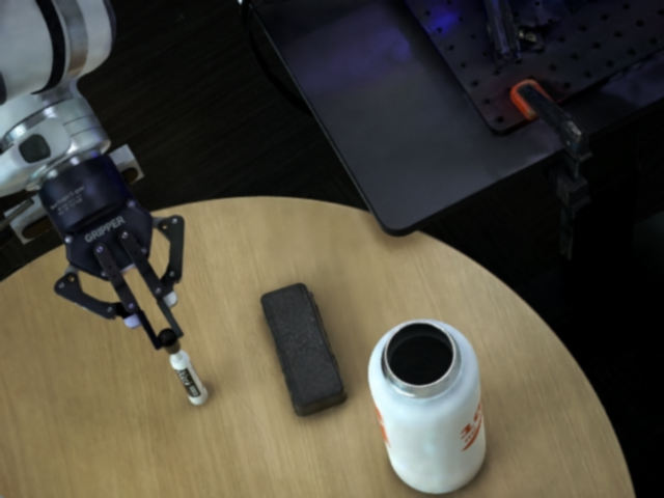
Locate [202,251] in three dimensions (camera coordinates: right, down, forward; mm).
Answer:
(-131, 3, 1492)

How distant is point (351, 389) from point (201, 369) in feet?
0.490

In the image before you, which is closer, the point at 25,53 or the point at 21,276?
the point at 25,53

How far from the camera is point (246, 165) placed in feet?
7.574

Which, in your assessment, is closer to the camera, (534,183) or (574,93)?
(574,93)

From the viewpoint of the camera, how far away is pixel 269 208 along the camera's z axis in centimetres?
150.5

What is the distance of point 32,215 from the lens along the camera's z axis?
1.374 metres

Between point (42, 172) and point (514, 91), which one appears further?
point (514, 91)

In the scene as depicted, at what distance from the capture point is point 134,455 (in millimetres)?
1403

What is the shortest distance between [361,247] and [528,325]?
18.6 centimetres

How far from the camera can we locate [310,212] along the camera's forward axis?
58.95 inches

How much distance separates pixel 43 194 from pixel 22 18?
17.5 centimetres

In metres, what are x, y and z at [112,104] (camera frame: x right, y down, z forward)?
(-0.358, -0.236, 2.391)

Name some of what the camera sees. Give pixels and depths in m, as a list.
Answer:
- black whiteboard eraser (312,365): 1.391 m
- white flask (436,391): 1.164 m
- black marker cap (167,339): 1.294 m
- white marker (197,388): 1.389 m

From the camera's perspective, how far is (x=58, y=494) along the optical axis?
4.577 ft

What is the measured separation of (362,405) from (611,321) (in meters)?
0.812

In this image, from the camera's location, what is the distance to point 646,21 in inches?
58.85

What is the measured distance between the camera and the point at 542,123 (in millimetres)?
1472
